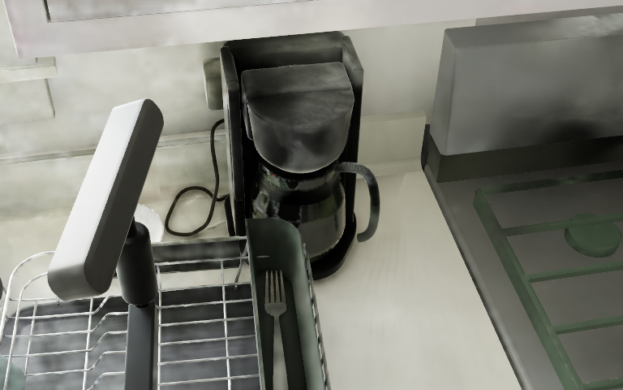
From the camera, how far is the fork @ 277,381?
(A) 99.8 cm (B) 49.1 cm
(A)
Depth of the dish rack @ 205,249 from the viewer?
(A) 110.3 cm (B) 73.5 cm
(A)
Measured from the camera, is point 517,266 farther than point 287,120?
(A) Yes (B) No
(A)
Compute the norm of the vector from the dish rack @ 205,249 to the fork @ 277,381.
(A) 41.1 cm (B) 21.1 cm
(B)
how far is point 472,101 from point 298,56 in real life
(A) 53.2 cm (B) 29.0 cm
(B)
